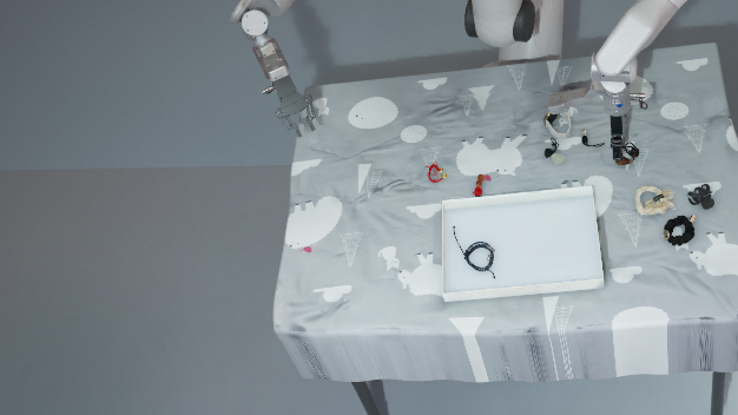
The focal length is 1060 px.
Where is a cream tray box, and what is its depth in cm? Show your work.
Position in the image: (532, 257)
Endpoints: (442, 250), (598, 236)
Apparent size = √((598 − 442)² + (250 − 236)²) = 157 px
Real size ≈ 33.8 cm
Depth = focal length × real size ÷ apparent size = 1060 × 33.8 ÷ 157 = 228.2 cm
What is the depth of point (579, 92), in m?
2.24
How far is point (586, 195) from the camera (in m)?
2.34
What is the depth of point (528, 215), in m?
2.34
